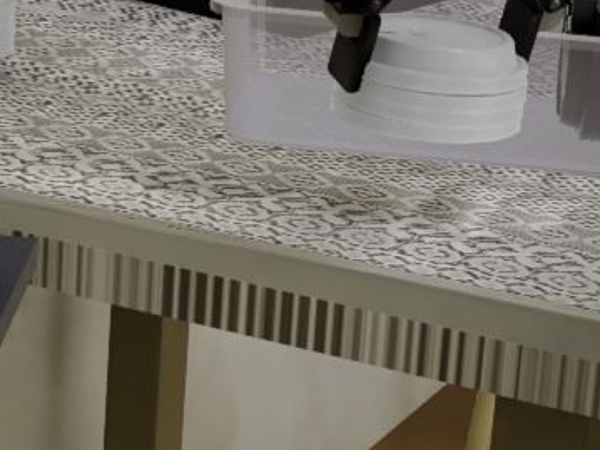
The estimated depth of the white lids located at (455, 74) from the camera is 113 centimeters.
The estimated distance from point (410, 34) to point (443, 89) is 4 centimeters.
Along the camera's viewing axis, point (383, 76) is 113 centimeters out.
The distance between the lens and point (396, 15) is 119 centimeters.
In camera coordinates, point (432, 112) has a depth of 113 centimeters.
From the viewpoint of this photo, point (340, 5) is 112 centimeters away.
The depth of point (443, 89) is 113 centimeters.
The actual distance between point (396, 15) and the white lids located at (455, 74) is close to 6 centimeters.
